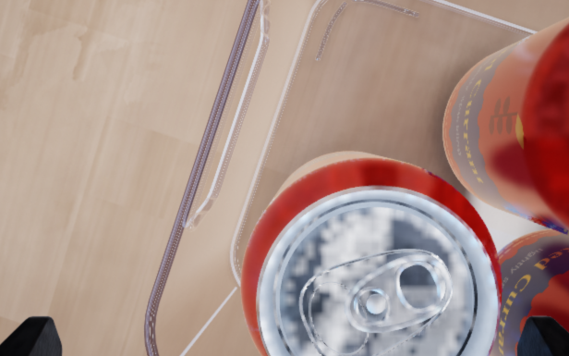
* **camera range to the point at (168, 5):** 10.2 inches
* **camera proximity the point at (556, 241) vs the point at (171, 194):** the point at (556, 241)
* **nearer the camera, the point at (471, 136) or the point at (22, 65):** the point at (471, 136)
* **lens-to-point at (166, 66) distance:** 10.3 inches
